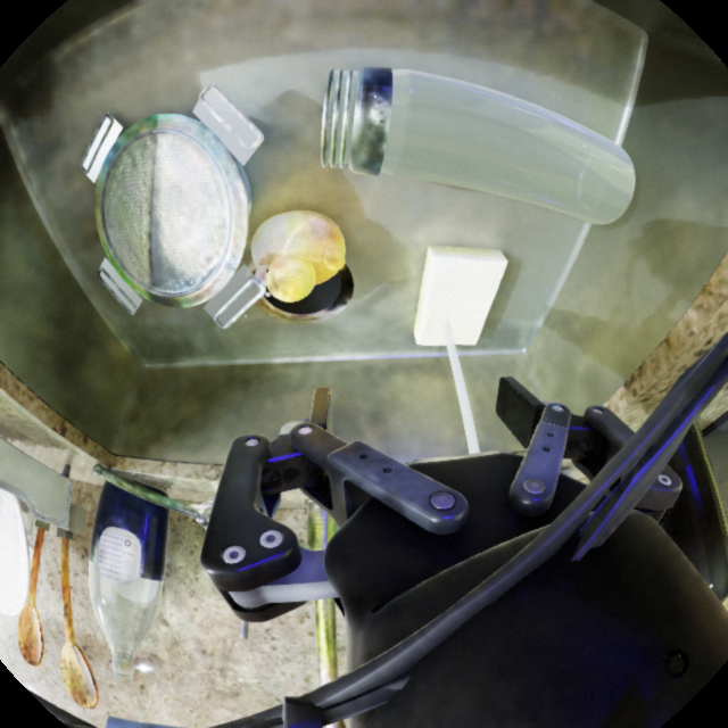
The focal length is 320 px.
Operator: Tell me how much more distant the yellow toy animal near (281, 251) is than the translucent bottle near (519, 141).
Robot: Approximately 86 millimeters.
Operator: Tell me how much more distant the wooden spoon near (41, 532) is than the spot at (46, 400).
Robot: Approximately 62 millimeters.
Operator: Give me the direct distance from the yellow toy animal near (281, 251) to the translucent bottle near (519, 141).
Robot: Approximately 170 millimeters.
